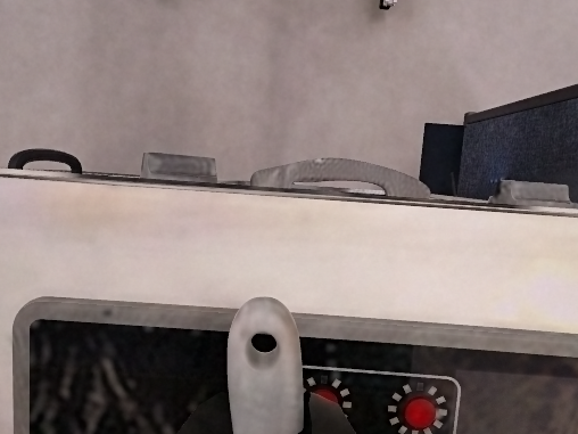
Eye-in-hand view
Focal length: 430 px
Relative to the camera, the pan @ column 262, row 376 sits at a depth of 10.5 cm.
Checking pixel column 440, row 255 against pixel column 164, row 89, the farther from the camera turns out to be pixel column 164, row 89.
Measured in 3D, the distance from pixel column 432, row 258 to pixel column 508, row 62 is 80.5 cm.
In this image, pixel column 278, row 91 is behind pixel column 432, row 258 by roughly 66.0 cm.
The nearer to the camera, of pixel column 192, row 313 and pixel column 399, row 76, is pixel column 192, row 313.
